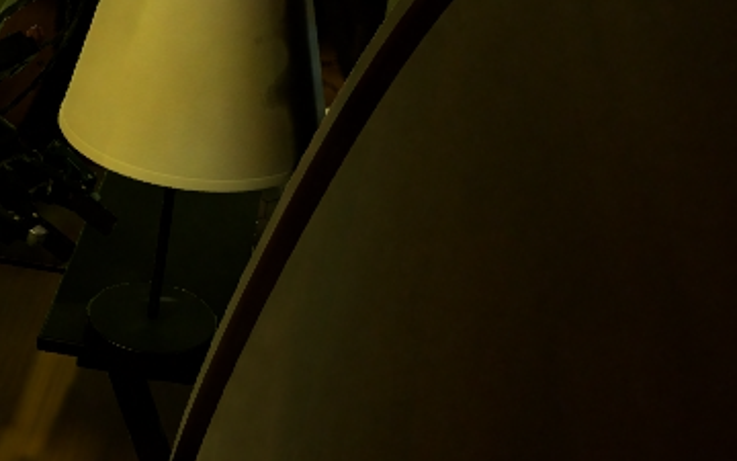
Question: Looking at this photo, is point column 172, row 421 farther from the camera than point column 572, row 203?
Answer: Yes

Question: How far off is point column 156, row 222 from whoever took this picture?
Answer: 172 centimetres

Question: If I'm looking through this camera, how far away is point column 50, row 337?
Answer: 151 centimetres

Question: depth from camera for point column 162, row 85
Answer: 127 centimetres

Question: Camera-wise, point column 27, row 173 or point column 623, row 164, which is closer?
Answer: Point column 623, row 164

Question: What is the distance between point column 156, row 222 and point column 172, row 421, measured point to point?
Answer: 88 centimetres

